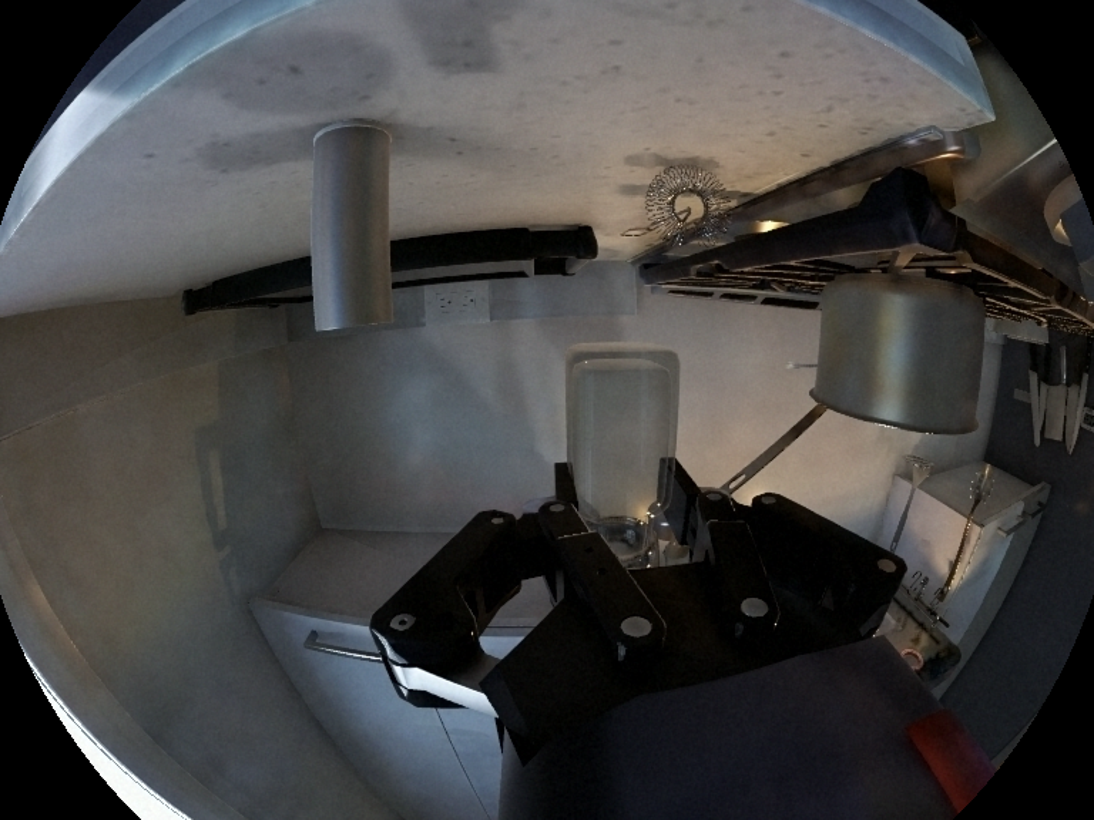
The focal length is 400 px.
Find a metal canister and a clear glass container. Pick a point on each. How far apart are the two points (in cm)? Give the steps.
Metal canister: at (345, 163), depth ≈ 11.1 cm
Clear glass container: at (637, 383), depth ≈ 12.8 cm
Offset in the image plane ≈ 13.0 cm
Depth offset = 12.8 - 11.1 = 1.7 cm
Total distance = sqrt(offset in the image plane^2 + depth offset^2) = sqrt(13.0^2 + 1.7^2) = 13.1 cm
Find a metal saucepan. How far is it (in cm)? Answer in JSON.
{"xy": [888, 368], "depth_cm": 20.3}
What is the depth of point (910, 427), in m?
0.193
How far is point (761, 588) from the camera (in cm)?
7.1
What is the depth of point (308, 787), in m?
0.448
